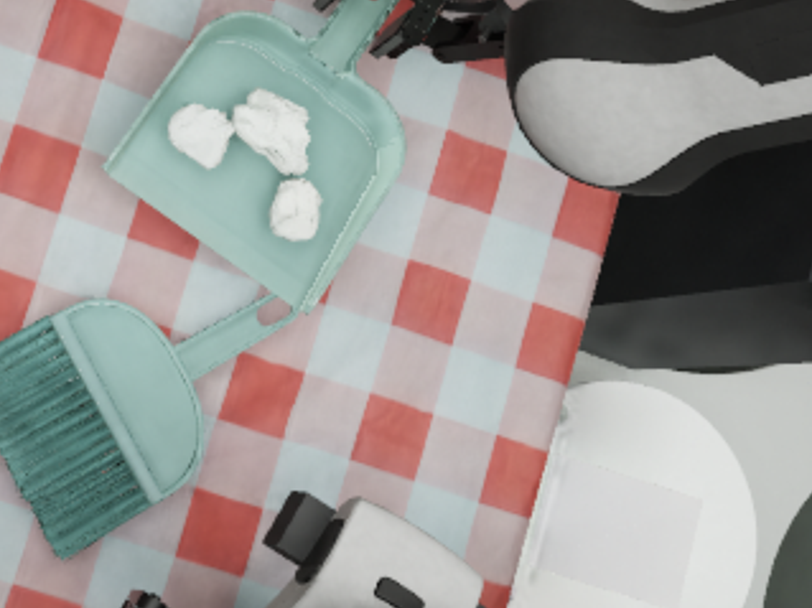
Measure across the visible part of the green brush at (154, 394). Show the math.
True span ≈ 10.9 cm
Edges: (101, 297), (195, 468)
Span in pixels = √((195 − 101)² + (468 − 297)²) = 195 px
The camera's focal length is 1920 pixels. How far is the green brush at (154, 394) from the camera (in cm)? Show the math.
Distance from the camera = focal length × true span ÷ span in pixels = 1920 × 10.9 ÷ 195 = 107.3 cm
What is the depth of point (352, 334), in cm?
111.1
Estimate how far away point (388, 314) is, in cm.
111.7
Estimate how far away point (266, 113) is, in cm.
105.4
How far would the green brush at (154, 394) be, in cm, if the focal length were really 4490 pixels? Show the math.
Distance from the camera = focal length × true span ÷ span in pixels = 4490 × 10.9 ÷ 195 = 251.0 cm
